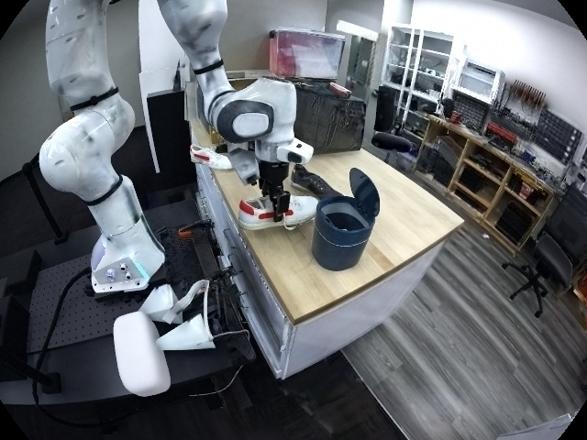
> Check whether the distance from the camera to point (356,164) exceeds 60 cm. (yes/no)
yes
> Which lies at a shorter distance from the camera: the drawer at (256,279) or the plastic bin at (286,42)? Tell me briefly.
The drawer, I think.
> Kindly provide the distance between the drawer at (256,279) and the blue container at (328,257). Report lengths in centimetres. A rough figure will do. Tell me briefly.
Approximately 24 cm.
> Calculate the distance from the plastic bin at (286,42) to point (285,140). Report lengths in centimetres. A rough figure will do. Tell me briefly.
About 96 cm apart.
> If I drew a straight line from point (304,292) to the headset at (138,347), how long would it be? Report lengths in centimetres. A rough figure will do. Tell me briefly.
Around 37 cm.
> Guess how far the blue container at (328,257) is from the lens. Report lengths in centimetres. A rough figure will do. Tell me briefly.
Roughly 55 cm.
